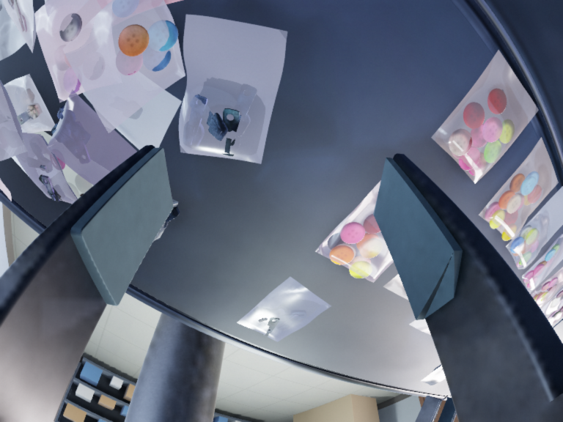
Is the gap between the camera and the surface at (218, 341) smaller than 80 centimetres? True or false?
Answer: True
What distance separates the button packet seen at (549, 265) from the camera, in centimetres? No need to be exact. Spell it out.
Answer: Seventeen centimetres
The surface at (449, 421) is it farther from camera than the surface at (561, 170)? True or false?
Answer: True
How far does the surface at (489, 31) lie from the point of view of this shot, in centimetres? No need to be exact. Spell it out.
Answer: Ten centimetres
Is the surface at (512, 34) further back in the scene than the surface at (443, 256)? True or false?
Answer: True
